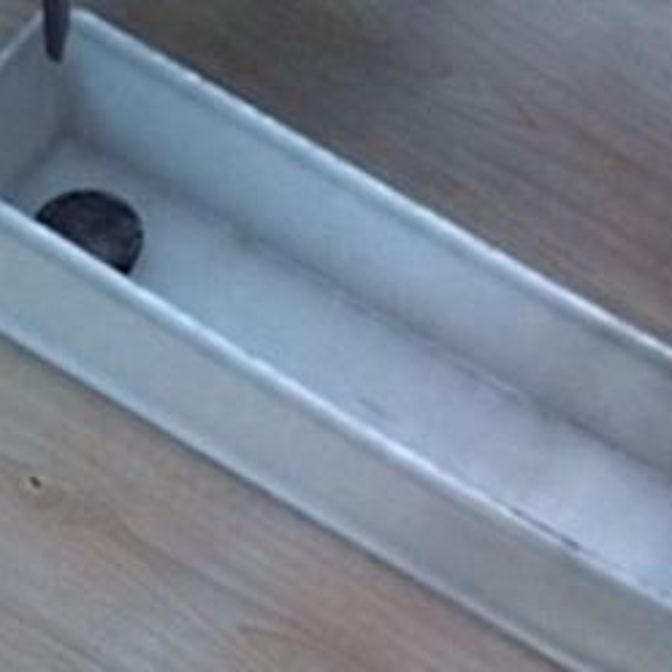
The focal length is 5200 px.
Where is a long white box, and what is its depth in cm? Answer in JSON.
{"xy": [597, 443], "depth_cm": 223.0}
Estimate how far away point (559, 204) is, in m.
2.302
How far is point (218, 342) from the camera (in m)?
2.140
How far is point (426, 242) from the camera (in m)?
2.190
